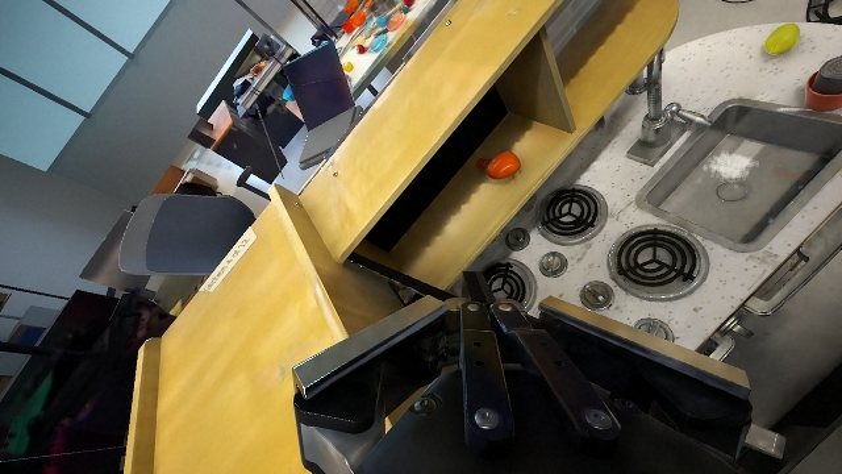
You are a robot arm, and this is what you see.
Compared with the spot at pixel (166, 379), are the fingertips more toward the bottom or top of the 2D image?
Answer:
top
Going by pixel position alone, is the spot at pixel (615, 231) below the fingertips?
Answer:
no
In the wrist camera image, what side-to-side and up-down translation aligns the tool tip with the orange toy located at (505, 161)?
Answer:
90 millimetres right, 43 millimetres up
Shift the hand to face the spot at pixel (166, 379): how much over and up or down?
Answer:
328 millimetres left, 198 millimetres down
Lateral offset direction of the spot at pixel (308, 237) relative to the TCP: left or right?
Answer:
left
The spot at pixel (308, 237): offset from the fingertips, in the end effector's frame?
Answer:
140 millimetres left, 21 millimetres down, 148 millimetres forward
